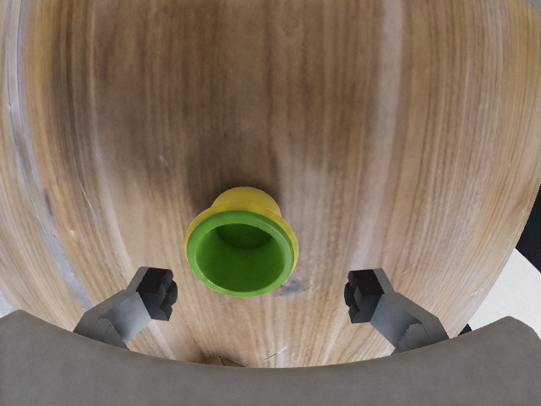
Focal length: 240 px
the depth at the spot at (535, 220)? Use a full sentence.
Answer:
Measured from the camera, the spot at (535, 220) is 25.7 centimetres away.
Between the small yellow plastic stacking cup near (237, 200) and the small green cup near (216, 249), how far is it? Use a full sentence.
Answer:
A straight line from the small green cup near (216, 249) to the small yellow plastic stacking cup near (237, 200) would be 3.6 centimetres long.
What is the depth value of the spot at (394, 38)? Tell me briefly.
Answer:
The spot at (394, 38) sits 9.7 centimetres from the camera.
